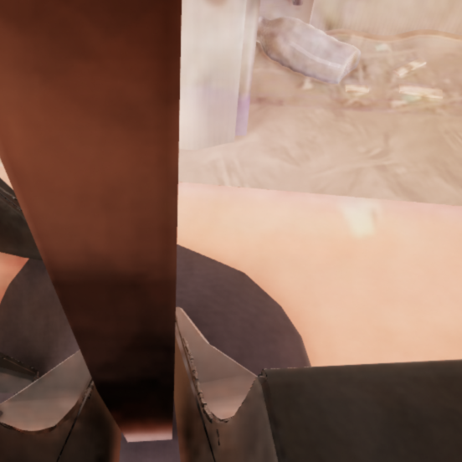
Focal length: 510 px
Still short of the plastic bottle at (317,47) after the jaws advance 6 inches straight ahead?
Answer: Yep.
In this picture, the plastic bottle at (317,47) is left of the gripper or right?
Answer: right
